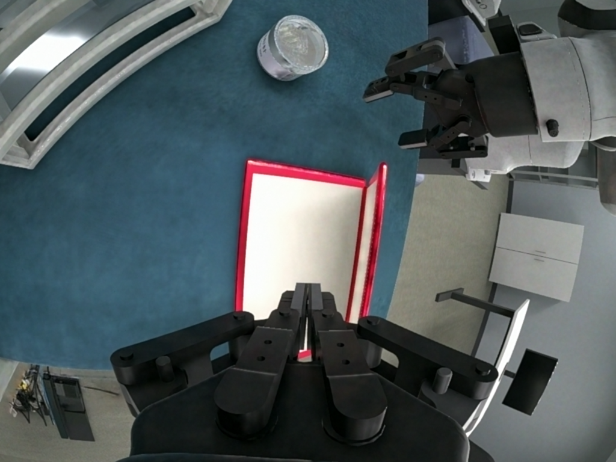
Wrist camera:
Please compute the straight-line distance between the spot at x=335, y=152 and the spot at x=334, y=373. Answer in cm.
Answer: Looks like 26.4 centimeters.
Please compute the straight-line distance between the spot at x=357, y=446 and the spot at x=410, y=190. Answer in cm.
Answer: Looks like 38.8 centimeters.
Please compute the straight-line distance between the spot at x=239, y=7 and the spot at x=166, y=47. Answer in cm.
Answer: Looks like 8.9 centimeters.
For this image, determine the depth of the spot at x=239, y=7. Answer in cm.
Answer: About 19.9 centimeters from the camera.
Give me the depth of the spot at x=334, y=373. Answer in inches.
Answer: Somewhere near 2.5 inches.
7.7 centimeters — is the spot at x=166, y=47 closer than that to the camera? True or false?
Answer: false
